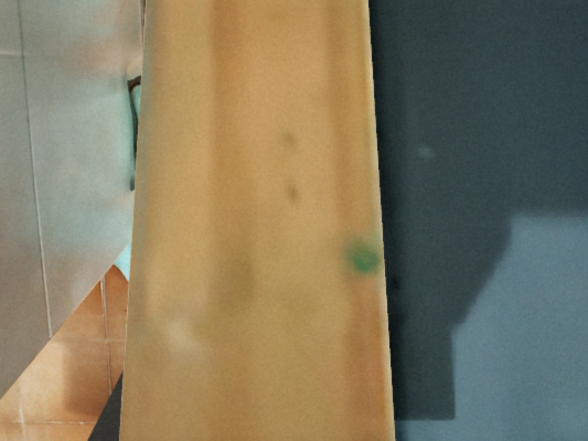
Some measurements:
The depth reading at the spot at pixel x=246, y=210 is 8.6 cm.
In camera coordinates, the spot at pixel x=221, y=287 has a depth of 8.2 cm.
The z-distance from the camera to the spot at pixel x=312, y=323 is 8.2 cm.
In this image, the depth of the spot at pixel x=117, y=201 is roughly 100.3 cm.
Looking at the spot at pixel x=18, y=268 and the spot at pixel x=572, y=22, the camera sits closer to the spot at pixel x=572, y=22.
